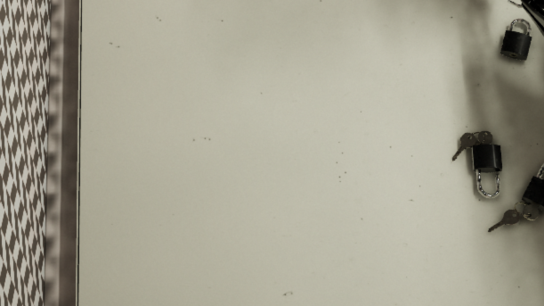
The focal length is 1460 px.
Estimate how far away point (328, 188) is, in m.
1.594
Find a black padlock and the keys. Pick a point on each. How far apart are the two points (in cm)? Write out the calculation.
Black padlock: at (488, 159), depth ≈ 160.4 cm
Keys: at (528, 210), depth ≈ 157.8 cm
Difference across the image ≈ 6.7 cm
Depth difference = 160.4 − 157.8 = 2.6 cm
Total distance = √(difference across the image² + depth difference²) = √(6.7² + 2.6²) = 7.2 cm
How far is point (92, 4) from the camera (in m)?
1.712
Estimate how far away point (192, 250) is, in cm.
154.9
